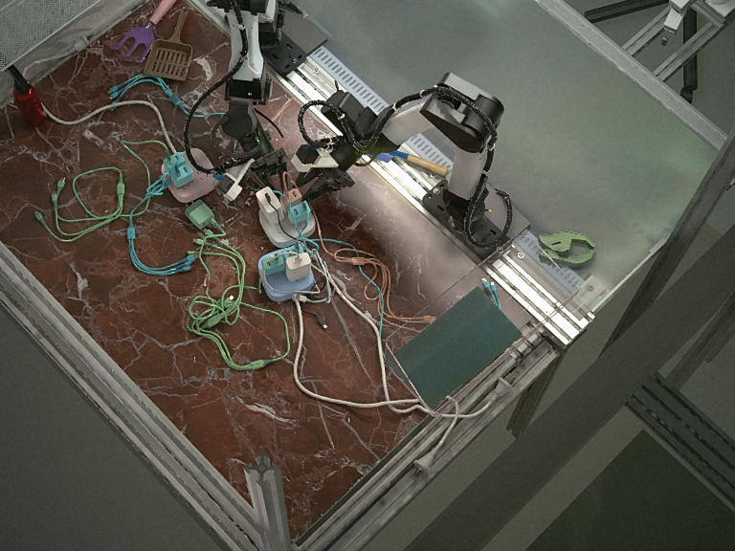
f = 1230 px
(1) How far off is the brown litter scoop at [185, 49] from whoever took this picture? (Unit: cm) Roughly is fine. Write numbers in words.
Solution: Two hundred sixty-eight centimetres.
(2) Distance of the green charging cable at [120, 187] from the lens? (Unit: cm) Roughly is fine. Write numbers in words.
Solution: Two hundred fifty-three centimetres.
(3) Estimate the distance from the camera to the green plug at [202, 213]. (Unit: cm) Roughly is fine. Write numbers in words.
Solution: Two hundred fifty centimetres.
